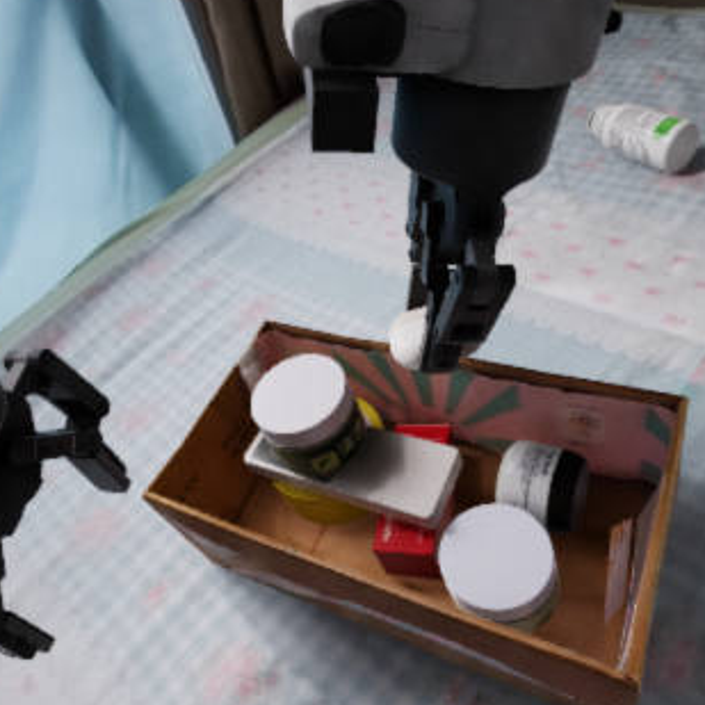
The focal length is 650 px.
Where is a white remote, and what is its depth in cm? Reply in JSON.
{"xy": [404, 477], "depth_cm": 41.8}
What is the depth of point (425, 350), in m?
0.36
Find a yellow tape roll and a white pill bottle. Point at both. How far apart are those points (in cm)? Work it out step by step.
Yellow tape roll: at (336, 514), depth ≈ 46.7 cm
White pill bottle: at (658, 138), depth ≈ 62.0 cm
Gap in the image plane ≈ 44.5 cm
Depth gap = 62.0 − 46.7 = 15.3 cm
Straight-line distance = √(gap in the image plane² + depth gap²) = √(44.5² + 15.3²) = 47.1 cm
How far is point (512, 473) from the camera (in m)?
0.41
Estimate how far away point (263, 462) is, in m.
0.46
